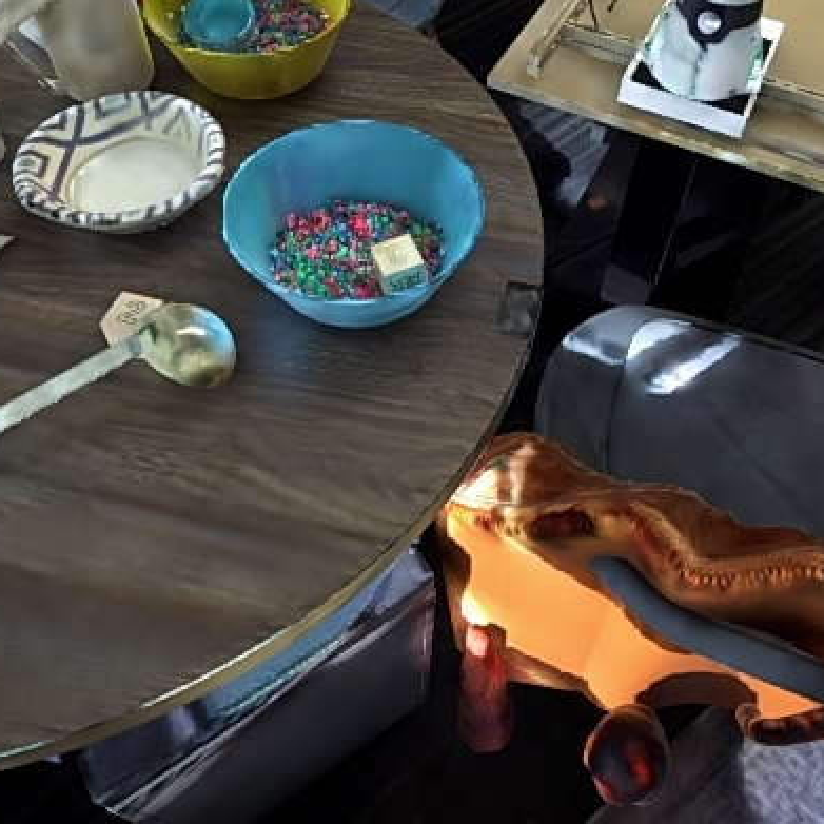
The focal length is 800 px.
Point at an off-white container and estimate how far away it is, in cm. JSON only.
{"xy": [76, 15], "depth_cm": 61.9}
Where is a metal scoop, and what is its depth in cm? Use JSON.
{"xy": [175, 342], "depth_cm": 47.7}
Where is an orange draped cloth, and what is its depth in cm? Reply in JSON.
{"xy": [546, 536], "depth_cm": 80.0}
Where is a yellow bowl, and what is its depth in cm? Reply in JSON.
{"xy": [224, 70], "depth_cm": 65.4}
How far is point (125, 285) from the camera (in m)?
0.568
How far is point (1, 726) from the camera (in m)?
0.392
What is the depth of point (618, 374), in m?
1.342
